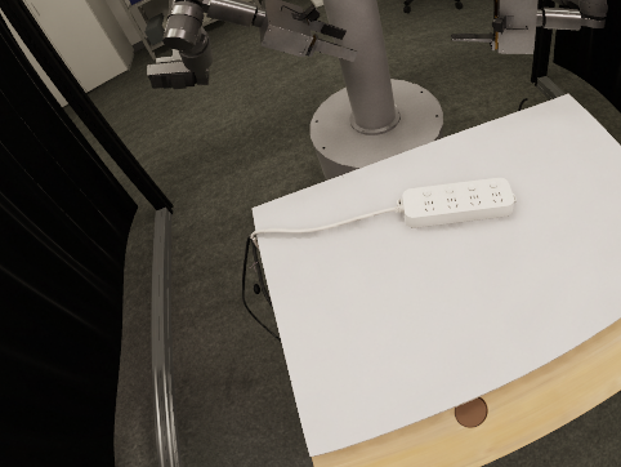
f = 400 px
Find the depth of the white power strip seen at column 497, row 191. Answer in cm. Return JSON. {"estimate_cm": 65.5}
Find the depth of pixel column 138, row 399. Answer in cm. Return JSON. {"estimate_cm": 134.4}
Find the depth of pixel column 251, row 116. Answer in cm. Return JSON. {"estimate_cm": 210.9}
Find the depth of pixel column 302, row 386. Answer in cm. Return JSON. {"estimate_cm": 59.1}
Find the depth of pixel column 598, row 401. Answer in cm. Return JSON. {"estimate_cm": 45.5}
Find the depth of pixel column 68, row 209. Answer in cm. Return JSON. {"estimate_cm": 137.7}
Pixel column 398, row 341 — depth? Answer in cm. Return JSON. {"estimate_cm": 59.2}
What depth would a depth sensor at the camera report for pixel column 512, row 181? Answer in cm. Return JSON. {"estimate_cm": 69.4}
